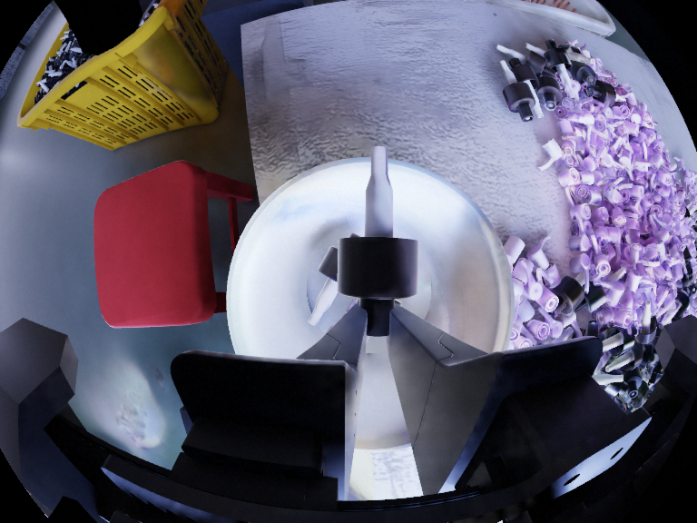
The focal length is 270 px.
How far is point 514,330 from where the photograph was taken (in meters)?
0.19

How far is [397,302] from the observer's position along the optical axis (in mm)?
184

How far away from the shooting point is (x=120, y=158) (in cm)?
63.5

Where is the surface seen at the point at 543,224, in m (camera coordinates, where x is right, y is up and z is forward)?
(0.185, 0.035, 0.212)

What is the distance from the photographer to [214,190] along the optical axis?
1.476 ft

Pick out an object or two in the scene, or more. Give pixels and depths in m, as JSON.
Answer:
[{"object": "black fitting", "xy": [390, 266], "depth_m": 0.088}, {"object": "yellow crate", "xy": [156, 41], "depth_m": 0.284}]

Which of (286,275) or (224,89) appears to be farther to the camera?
(224,89)

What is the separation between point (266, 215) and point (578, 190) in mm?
280

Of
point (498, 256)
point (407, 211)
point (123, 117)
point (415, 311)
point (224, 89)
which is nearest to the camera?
point (498, 256)

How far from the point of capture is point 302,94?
215 millimetres

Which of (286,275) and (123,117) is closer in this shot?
(286,275)

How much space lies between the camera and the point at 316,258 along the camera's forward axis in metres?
0.21

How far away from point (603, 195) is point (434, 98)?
0.695ft

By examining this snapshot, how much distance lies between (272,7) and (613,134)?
1.472 feet

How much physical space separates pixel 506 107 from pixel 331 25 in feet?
0.67

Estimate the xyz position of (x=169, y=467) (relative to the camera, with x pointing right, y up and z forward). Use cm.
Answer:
(-63.8, -73.2, 62.2)

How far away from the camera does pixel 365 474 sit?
13.4 cm

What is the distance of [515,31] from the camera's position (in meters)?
0.21
